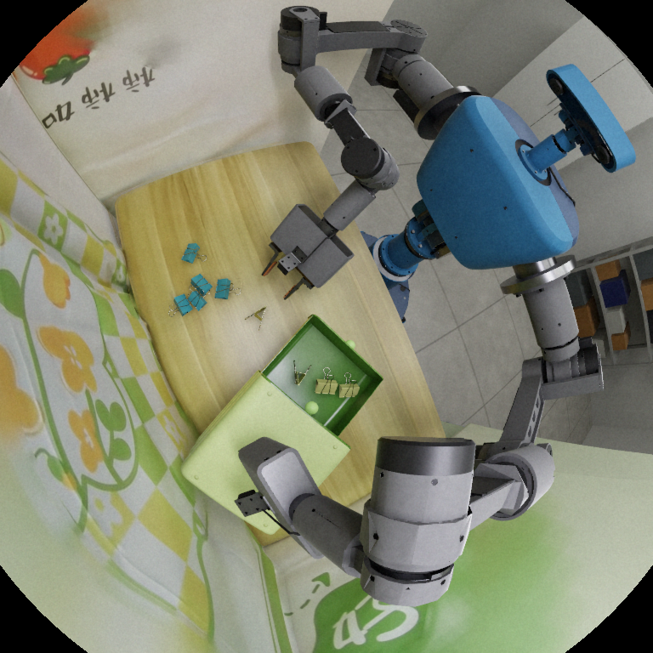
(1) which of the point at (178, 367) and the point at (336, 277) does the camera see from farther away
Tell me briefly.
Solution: The point at (336, 277) is deeper.
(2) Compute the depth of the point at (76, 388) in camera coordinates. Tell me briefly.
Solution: Maybe 19cm.
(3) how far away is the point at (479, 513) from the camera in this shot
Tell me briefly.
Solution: It's about 14cm away.
